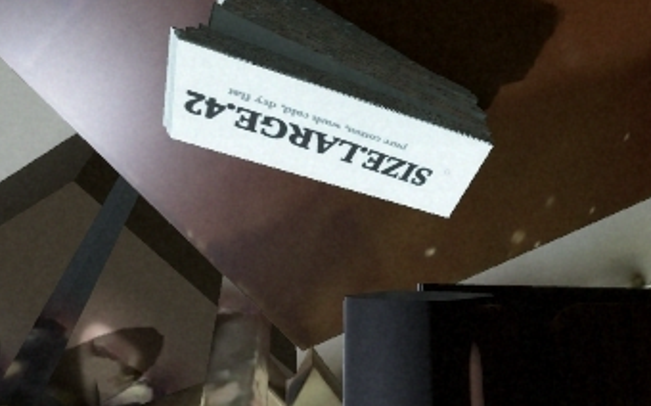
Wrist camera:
So how far away from us is the spot at <90, 251> in this picture? (Unit: inches)
Answer:
25.2
From the camera, how far is the spot at <422, 106>? (Unit: inches)
Answer:
7.2
Do you think the spot at <393, 108> or the spot at <546, 290> is closer to the camera?
Answer:
spot at <546, 290>
how far is the spot at <418, 144> from the spot at <46, 320> in real life
(Unit: inches)
Answer:
21.4
Which of the two, the spot at <46, 320> or the spot at <418, 144>, is further from the camera?
Answer:
spot at <46, 320>
How far is it from the spot at <393, 108> over to the spot at <422, 106>? (Unit: inches)
Answer:
0.7
What's the spatial distance between the spot at <330, 60> and the spot at <546, 290>? (Unit: inches)
Answer:
5.1
How far off is the spot at <330, 60> from whoever took this picture? (Unit: inches)
Answer:
6.6
